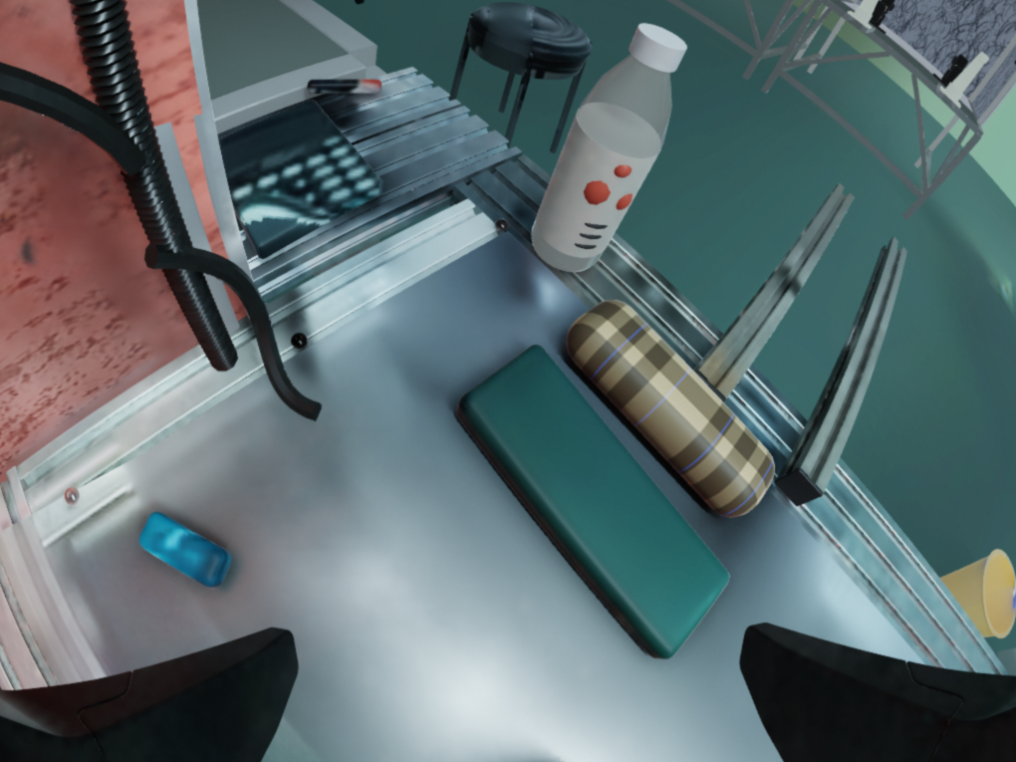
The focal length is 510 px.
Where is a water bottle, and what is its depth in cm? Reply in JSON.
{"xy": [641, 96], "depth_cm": 26.8}
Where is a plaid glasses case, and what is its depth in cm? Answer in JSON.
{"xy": [660, 394], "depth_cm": 30.1}
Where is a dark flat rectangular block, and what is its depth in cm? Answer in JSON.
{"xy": [292, 170], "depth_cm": 36.9}
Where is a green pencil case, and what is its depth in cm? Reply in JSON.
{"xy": [522, 397], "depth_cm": 29.8}
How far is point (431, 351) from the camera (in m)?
0.328
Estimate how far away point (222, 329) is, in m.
0.264
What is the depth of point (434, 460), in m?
0.288
